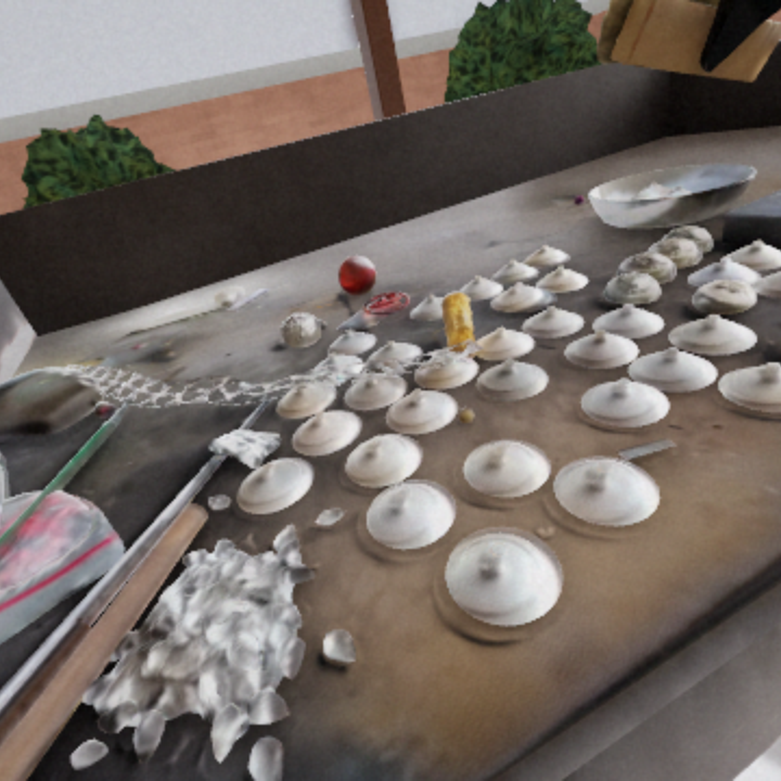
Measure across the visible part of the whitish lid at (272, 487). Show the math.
Physical size ≈ 2.8 cm
Edge pixels: (241, 506), (311, 464)
Apparent size = √((311 - 241)² + (506 - 464)²) = 82 px
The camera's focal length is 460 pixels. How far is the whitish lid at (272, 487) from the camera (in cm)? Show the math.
Depth = focal length · physical size / apparent size = 460 · 2.8 / 82 = 15.7 cm
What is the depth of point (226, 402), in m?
0.209
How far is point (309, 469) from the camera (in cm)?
16.6
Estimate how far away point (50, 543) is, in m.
0.151
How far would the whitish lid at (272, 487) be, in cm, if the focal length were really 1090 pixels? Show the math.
Depth = focal length · physical size / apparent size = 1090 · 2.8 / 82 = 37.2 cm
